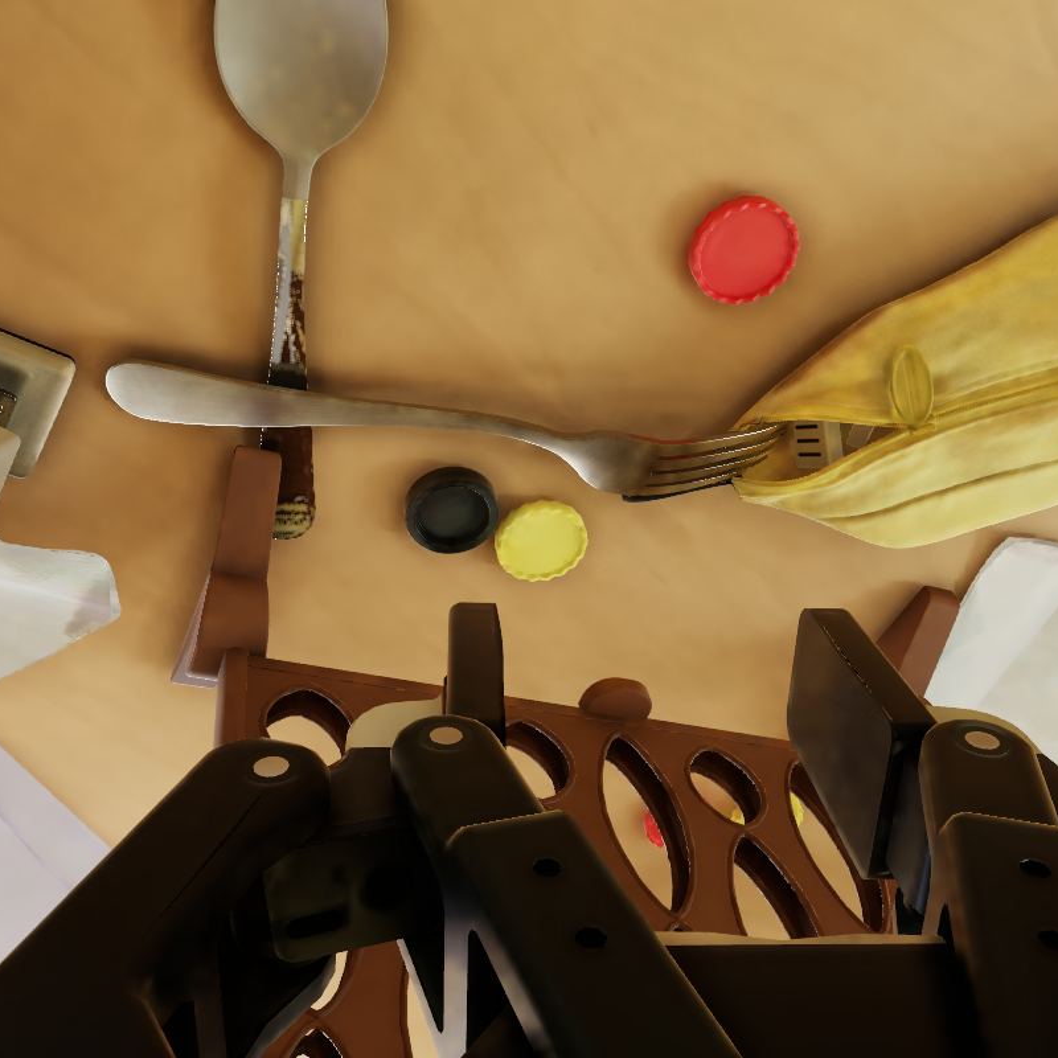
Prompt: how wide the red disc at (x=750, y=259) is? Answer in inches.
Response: 1.2 inches wide.

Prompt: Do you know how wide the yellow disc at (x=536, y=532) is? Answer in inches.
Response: About 1.2 inches.

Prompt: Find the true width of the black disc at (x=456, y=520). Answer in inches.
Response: Best guess: 1.3 inches.

